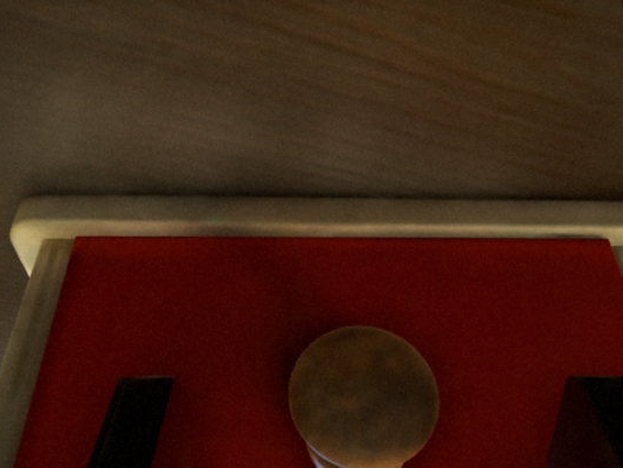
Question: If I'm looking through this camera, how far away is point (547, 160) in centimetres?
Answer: About 14.4 centimetres

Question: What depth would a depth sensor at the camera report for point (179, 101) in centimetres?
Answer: About 13.1 centimetres

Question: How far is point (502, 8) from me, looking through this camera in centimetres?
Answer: About 11.6 centimetres

